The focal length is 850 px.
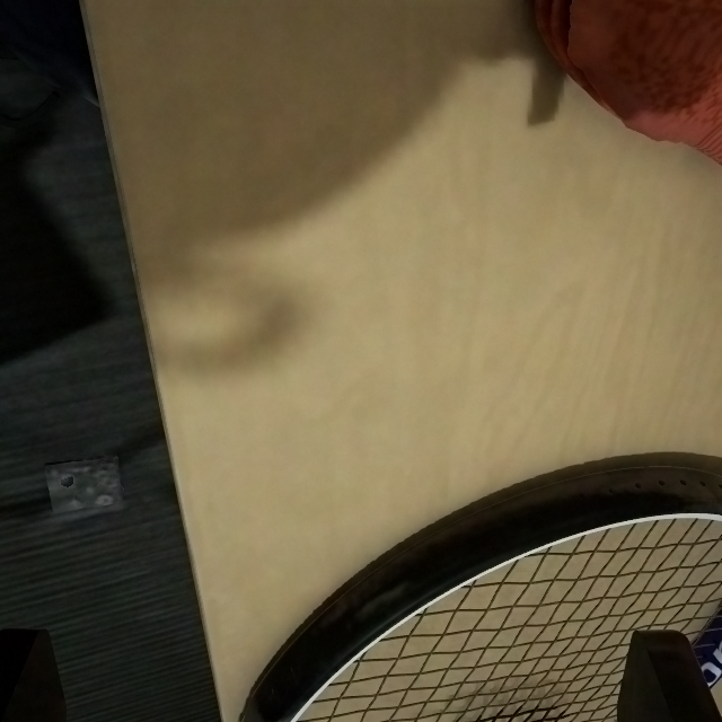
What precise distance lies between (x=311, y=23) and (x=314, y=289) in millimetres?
72

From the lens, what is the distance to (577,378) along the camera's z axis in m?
0.30

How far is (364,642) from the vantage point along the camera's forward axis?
0.31 metres

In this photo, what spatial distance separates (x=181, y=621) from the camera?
1596 mm

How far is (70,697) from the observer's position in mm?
1637

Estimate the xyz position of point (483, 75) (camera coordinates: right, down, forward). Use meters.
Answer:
(0.030, -0.069, 0.207)

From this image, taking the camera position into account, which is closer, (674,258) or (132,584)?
(674,258)

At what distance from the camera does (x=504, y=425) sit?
0.982 ft

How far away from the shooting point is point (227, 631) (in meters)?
0.32

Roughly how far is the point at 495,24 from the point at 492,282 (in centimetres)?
7.7

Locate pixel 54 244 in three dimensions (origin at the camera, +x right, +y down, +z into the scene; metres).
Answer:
(-0.367, -0.140, 1.019)

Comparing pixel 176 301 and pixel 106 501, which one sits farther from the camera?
pixel 106 501

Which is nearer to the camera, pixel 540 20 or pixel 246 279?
pixel 540 20

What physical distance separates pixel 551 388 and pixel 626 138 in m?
0.09

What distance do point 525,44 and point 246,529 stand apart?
0.18 meters

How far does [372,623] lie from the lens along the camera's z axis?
1.024 feet

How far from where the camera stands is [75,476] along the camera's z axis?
49.81 inches

